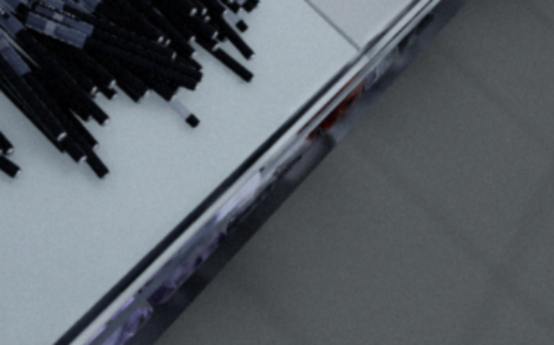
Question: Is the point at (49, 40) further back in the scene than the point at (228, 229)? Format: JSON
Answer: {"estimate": false}

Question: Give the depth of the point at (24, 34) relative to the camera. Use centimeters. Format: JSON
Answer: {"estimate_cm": 48}

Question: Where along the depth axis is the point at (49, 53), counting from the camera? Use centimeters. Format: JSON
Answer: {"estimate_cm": 49}

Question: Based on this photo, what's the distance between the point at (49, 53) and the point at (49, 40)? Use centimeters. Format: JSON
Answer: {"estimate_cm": 3}

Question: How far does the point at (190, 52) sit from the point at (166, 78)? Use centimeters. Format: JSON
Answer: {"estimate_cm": 5}

